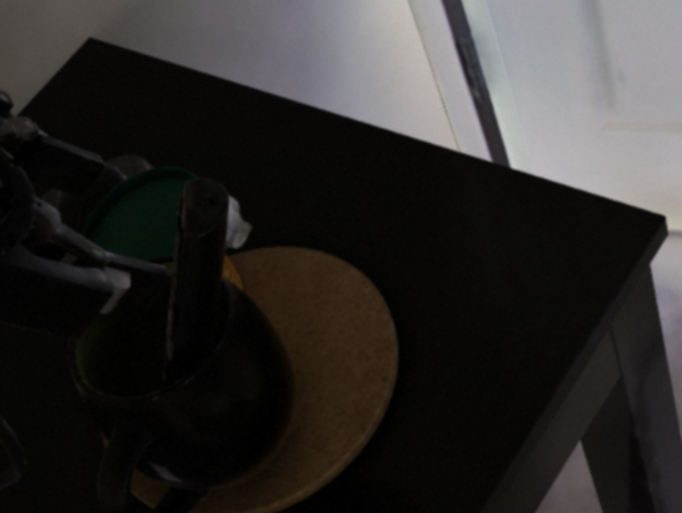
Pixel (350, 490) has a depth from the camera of 654 mm.
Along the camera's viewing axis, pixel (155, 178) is 731 mm out.
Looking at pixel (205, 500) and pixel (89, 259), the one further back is pixel (205, 500).
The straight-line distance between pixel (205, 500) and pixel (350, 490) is 81 mm.
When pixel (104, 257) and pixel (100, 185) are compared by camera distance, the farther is pixel (100, 185).
